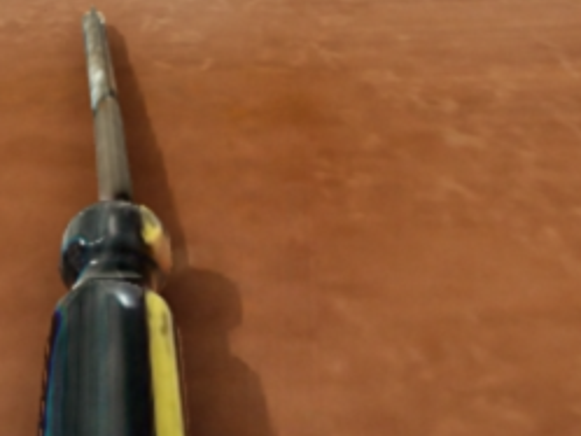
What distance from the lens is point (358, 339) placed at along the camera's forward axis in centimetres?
9.7

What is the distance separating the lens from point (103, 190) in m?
0.096

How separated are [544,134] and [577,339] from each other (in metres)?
0.054

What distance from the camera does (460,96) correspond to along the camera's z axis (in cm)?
15.1

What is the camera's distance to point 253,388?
86 mm

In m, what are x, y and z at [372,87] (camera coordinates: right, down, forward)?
(0.015, -0.030, 0.149)

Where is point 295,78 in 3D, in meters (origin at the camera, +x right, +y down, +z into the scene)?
(-0.002, -0.033, 0.147)

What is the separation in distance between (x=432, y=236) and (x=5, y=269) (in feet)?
0.244

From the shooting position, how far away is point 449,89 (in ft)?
0.501

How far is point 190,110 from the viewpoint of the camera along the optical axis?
0.132m

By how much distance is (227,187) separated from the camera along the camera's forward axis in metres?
0.116

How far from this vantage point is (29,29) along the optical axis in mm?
147

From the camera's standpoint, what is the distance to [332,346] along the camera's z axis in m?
0.095

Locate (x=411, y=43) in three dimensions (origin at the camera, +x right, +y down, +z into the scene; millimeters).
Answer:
(26, -44, 167)
